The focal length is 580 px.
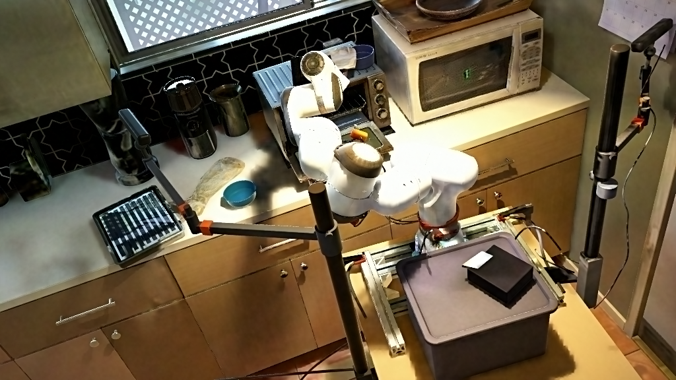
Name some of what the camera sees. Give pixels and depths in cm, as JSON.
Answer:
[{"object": "coffee grinder", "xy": [199, 121], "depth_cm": 218.9}, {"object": "white microwave", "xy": [488, 57], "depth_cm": 208.5}, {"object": "metal cylindrical container", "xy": [231, 105], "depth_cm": 226.1}, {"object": "drawer", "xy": [507, 163], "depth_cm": 216.7}, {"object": "rectangular slatted rack", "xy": [141, 218], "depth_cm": 200.9}]

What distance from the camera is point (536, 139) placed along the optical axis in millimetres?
2185

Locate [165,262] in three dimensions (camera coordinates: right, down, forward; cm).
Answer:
(-58.3, 24.4, 196.2)

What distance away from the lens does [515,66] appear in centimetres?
211.8

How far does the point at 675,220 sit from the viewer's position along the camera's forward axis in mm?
1956

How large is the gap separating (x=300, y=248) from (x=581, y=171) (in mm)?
1194

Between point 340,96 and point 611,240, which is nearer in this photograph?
point 340,96

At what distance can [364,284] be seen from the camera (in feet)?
6.063

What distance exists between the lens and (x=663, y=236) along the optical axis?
2034 mm

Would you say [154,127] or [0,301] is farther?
[154,127]

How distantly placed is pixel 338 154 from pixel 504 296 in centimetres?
53.9

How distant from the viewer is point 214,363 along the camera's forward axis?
232.7cm

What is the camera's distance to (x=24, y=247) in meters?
2.031

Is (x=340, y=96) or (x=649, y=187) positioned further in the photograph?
(x=649, y=187)

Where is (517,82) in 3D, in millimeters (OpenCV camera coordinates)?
(671, -402, 2178)

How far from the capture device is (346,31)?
94.13 inches

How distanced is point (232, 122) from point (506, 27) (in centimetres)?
108.7

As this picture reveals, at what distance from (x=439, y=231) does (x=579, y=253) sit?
120.0 centimetres
